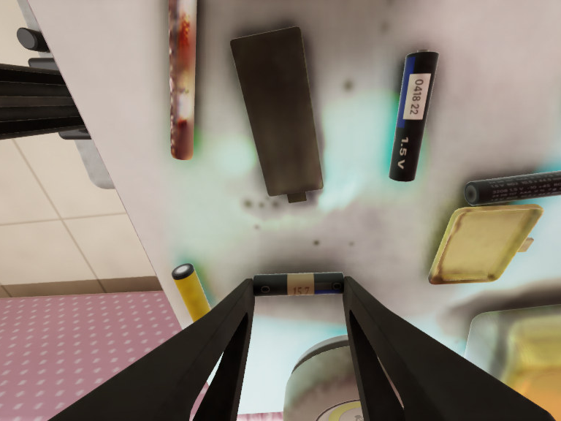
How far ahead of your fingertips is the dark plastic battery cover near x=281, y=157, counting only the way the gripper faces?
Around 0.3 inches forward.

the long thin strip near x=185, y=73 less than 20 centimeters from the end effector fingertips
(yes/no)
yes

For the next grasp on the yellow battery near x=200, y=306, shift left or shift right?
Left, as far as I can tell.

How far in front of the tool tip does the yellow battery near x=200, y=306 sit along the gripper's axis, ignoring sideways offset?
0.2 inches.

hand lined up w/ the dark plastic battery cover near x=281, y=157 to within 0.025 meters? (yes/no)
no

